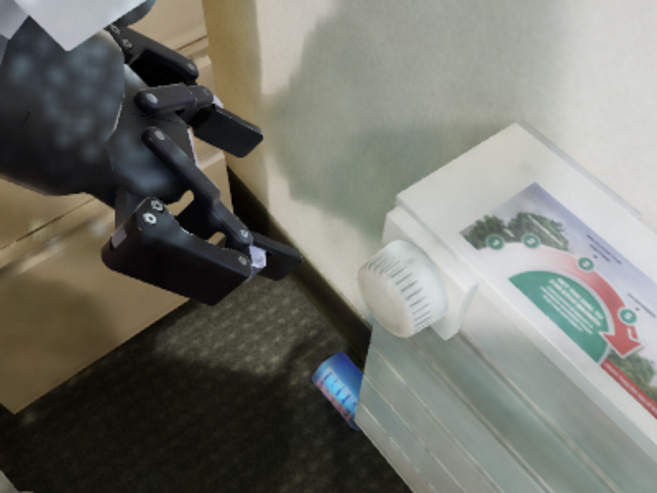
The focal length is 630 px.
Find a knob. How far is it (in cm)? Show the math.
Pixel: (395, 304)
Endpoints: (377, 252), (426, 326)
Size in the image = sqrt((426 - 377)^2 + (326 - 252)^2) = 89 px
Physical size ≈ 6.0 cm
Depth = focal length * physical size / size in the image = 630 * 6.0 / 89 = 42.5 cm
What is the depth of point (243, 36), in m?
0.78
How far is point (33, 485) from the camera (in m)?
0.90
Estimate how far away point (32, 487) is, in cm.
89.6
